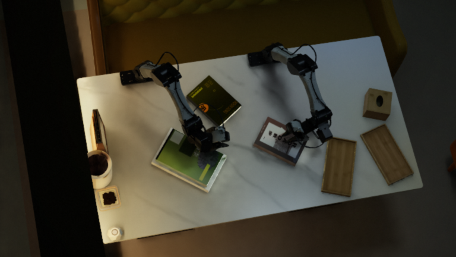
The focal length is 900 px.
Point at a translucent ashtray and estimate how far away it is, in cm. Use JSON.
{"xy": [104, 198], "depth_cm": 396.9}
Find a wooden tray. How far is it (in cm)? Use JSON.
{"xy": [393, 171], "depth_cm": 418.6}
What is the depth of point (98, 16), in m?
4.427
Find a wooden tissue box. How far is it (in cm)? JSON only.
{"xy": [373, 99], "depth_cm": 422.1}
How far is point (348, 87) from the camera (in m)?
4.326
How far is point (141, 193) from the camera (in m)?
4.026
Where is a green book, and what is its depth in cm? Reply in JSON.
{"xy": [174, 156], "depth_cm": 404.2}
